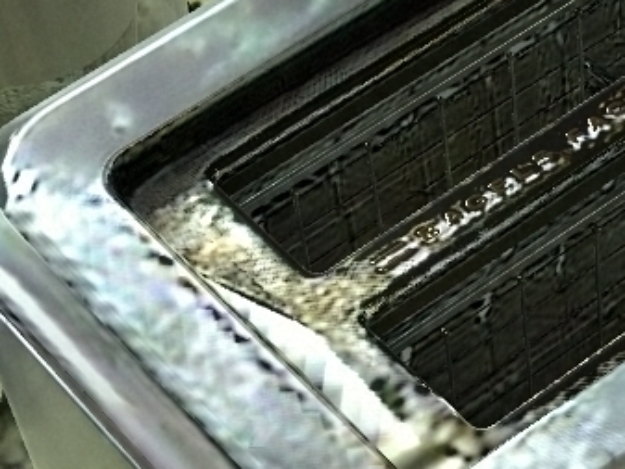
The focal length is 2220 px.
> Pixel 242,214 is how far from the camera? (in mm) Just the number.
486
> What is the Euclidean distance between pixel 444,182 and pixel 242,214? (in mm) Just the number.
88
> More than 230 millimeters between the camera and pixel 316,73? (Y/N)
Y
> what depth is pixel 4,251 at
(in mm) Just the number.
477
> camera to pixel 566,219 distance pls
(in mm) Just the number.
497
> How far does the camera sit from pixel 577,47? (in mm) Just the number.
561
